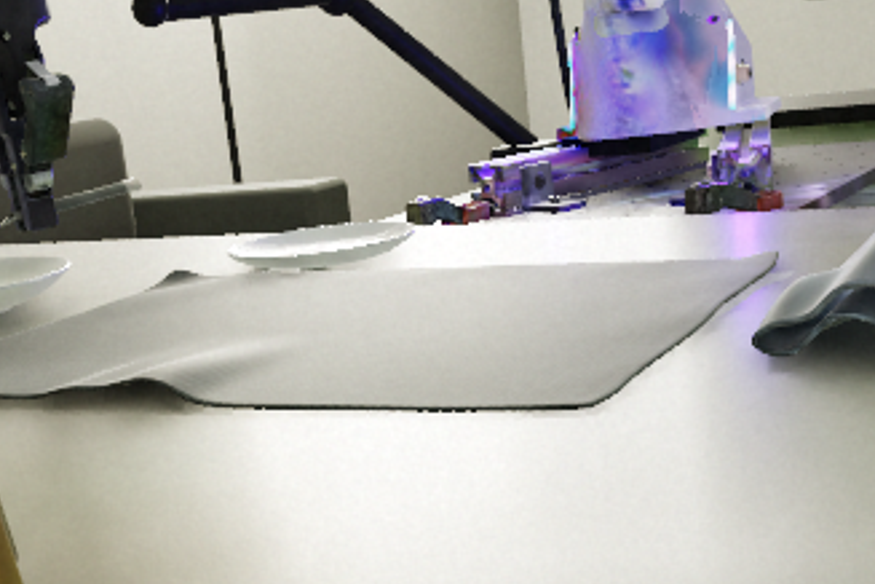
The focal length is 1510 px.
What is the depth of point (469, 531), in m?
0.473
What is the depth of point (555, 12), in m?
1.476
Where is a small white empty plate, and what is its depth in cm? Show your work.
Pixel: (271, 247)
Opposite edges: (228, 257), (411, 236)
Apparent size = √((411 - 228)² + (257 - 236)²) = 184 px
Physical size ≈ 13.0 cm
Depth = focal length · physical size / apparent size = 1510 · 13.0 / 184 = 106.7 cm
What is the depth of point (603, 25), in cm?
125.7
